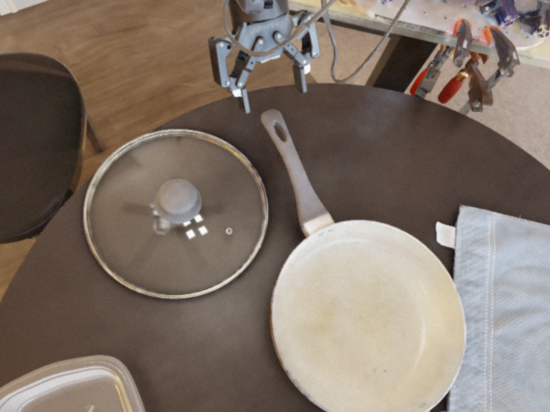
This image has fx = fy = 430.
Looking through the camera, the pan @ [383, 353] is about 24 in away.
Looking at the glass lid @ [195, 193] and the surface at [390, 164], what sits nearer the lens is the glass lid @ [195, 193].
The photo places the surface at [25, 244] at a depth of 52 in.
